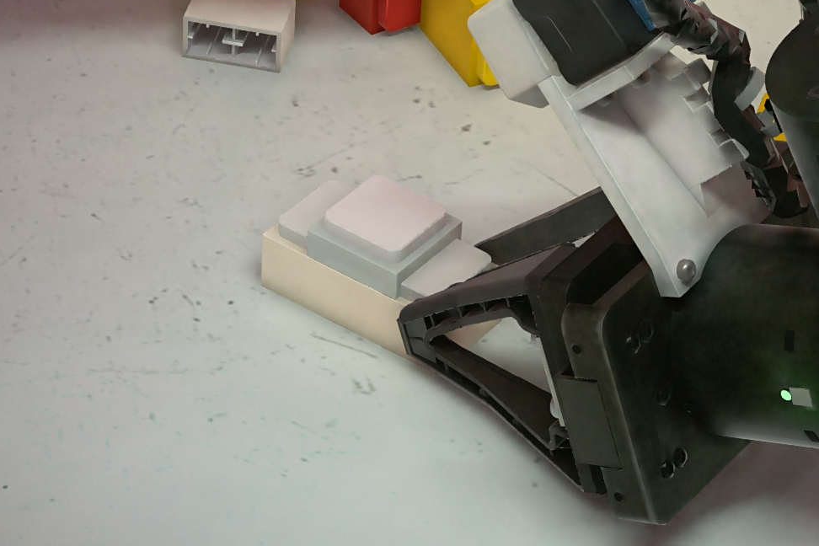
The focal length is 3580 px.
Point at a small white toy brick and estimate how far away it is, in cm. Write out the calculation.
Position in the image: (217, 9)
Edges: (182, 18), (293, 36)
Size in pixels = √((293 - 182)² + (36 - 18)²) = 112 px
True size ≈ 3.7 cm
Depth = focal length · true size / size in pixels = 3580 · 3.7 / 112 = 118.3 cm
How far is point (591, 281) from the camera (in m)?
0.937
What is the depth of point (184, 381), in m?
1.004
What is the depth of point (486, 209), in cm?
107.6
